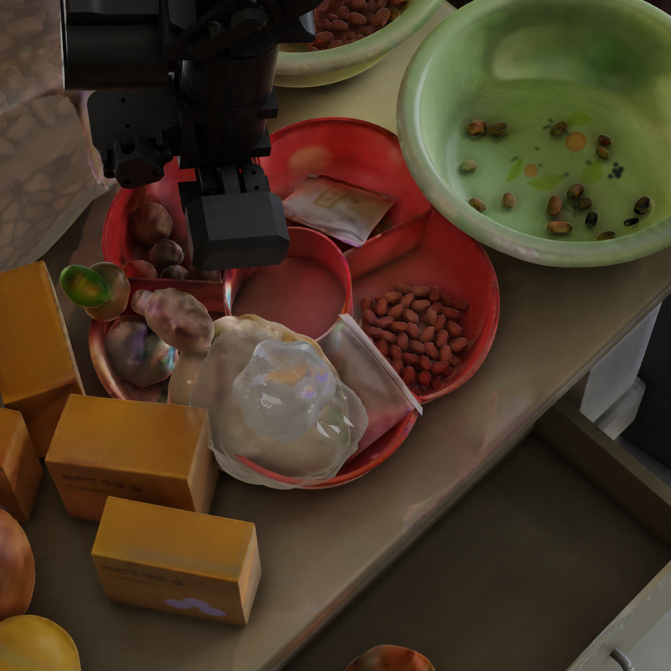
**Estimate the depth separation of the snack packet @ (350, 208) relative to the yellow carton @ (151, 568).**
The snack packet @ (350, 208) sits 7.1 inches further back.

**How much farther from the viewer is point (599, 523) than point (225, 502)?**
Approximately 10.9 inches.

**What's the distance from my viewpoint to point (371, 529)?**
The depth is 42.2 inches.

